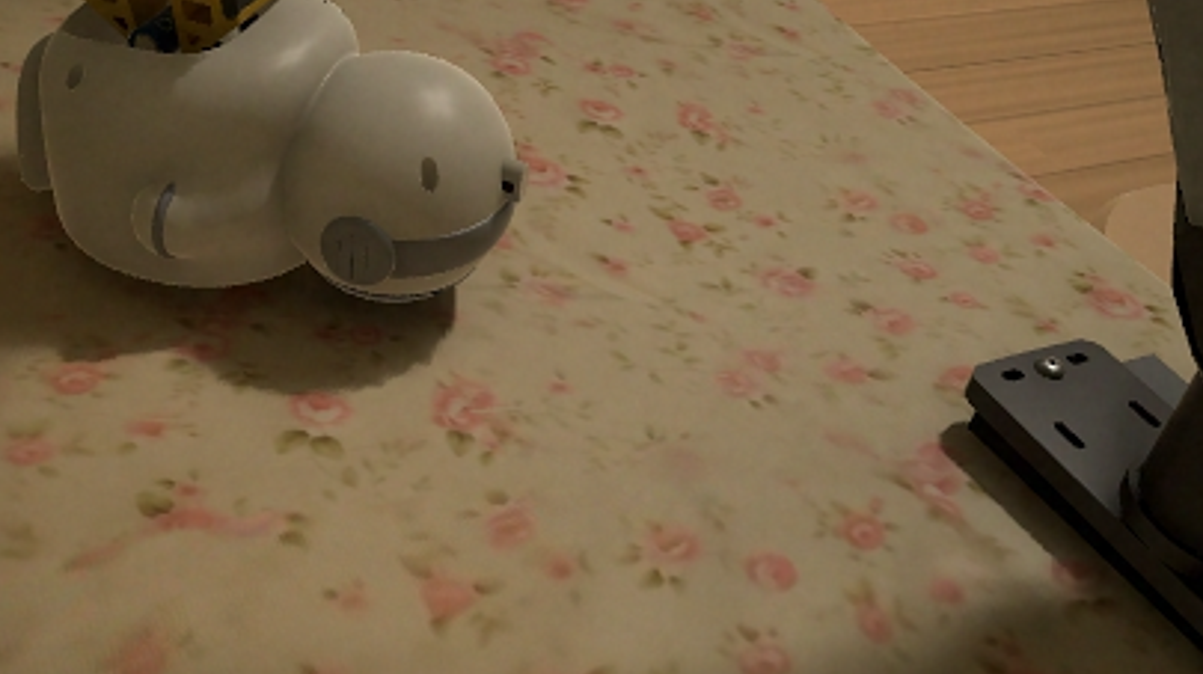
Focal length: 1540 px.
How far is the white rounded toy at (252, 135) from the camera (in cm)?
55.1
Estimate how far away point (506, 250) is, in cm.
62.5
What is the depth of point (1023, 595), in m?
0.527
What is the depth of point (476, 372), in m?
0.561
